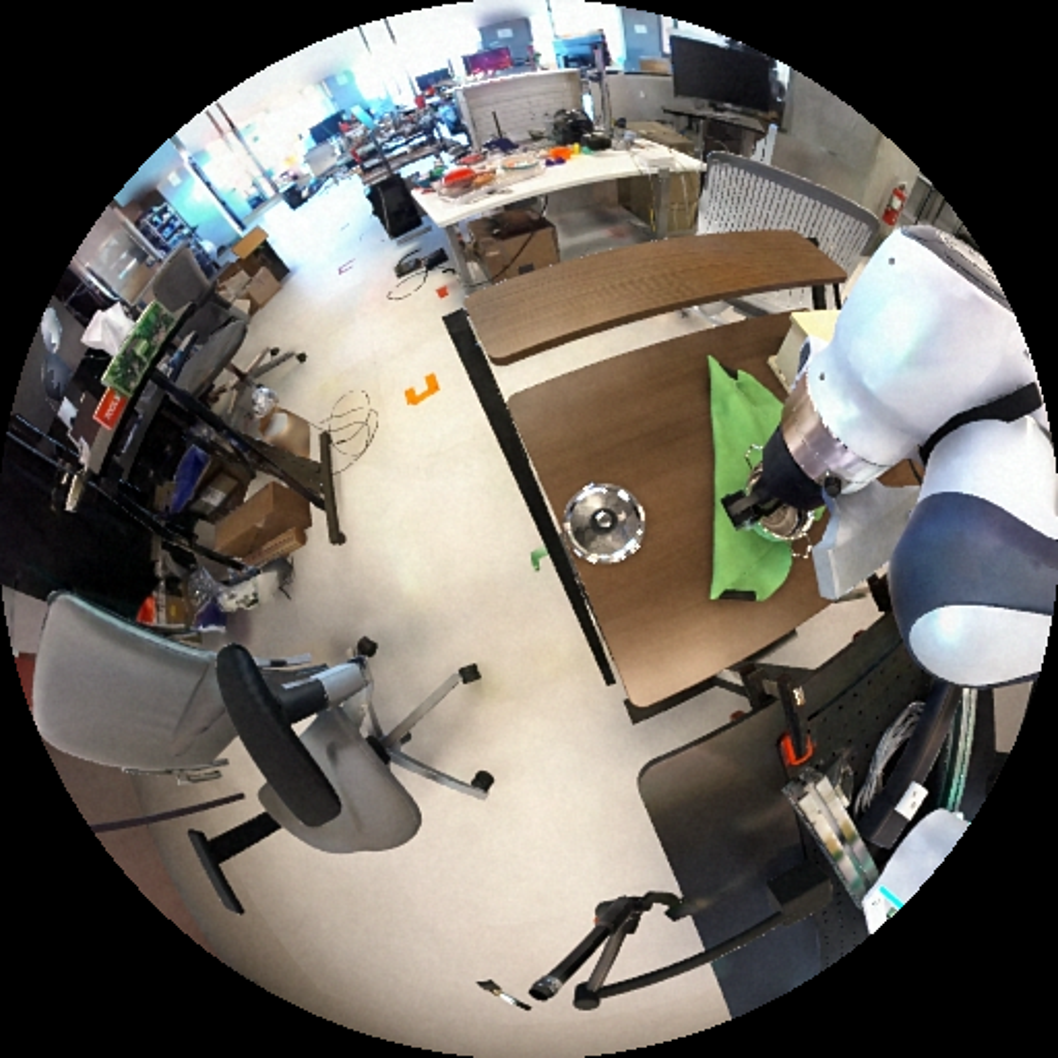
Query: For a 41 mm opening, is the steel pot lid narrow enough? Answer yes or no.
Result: No.
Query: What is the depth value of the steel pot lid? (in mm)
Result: 433 mm.
